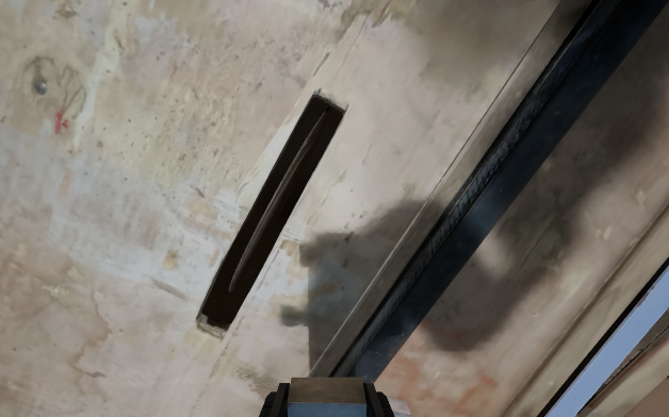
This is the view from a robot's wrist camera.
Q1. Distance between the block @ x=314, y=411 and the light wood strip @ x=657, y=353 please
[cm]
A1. Somewhere around 46.3 cm.

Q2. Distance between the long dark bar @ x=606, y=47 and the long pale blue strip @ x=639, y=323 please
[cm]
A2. Somewhere around 33.0 cm.

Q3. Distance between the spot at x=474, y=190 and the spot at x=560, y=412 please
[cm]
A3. Somewhere around 34.6 cm.

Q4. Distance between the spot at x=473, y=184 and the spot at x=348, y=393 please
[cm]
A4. Somewhere around 23.4 cm.

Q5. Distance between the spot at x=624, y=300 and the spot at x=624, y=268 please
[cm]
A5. Somewhere around 4.4 cm.

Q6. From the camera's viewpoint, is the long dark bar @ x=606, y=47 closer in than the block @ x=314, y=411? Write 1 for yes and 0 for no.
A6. 0

